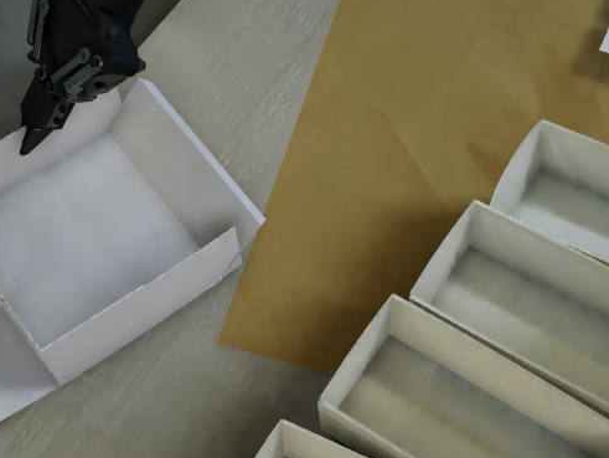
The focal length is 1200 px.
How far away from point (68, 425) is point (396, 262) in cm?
24.6

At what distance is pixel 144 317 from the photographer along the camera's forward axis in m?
0.792

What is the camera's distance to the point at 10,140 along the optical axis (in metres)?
0.830

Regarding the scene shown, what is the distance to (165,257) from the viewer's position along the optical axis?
83.4cm

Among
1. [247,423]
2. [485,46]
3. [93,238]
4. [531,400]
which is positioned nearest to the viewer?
[531,400]

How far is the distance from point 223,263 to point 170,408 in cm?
10.5

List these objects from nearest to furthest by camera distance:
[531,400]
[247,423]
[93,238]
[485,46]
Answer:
[531,400] → [247,423] → [93,238] → [485,46]

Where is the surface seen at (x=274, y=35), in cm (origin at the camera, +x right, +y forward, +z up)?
(-2.3, 93.2, 15.0)

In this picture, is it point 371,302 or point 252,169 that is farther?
point 252,169

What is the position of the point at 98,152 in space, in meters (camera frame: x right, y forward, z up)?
(-0.151, 0.880, 0.056)

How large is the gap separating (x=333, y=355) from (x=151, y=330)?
124 millimetres

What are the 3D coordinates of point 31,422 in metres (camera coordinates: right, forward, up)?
(-0.178, 0.779, -0.127)

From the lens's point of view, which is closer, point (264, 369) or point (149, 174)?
point (264, 369)

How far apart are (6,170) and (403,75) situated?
0.301 meters

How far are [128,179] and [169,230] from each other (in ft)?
0.176

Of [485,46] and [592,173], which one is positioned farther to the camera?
[485,46]

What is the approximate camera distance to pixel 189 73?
917 millimetres

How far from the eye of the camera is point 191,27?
939mm

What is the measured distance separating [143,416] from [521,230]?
272mm

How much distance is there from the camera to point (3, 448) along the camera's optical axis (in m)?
0.771

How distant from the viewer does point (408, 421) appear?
27.92 inches

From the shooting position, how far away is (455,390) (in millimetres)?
718

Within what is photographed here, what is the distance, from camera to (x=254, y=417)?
77.4cm
